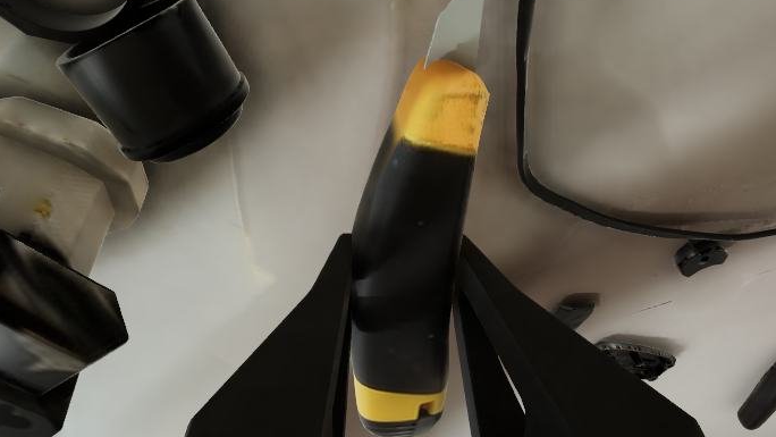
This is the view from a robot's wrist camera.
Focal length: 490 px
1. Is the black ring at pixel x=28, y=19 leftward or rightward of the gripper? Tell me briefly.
Left, no doubt.
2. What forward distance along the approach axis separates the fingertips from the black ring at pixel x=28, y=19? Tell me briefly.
Approx. 0.6 cm.
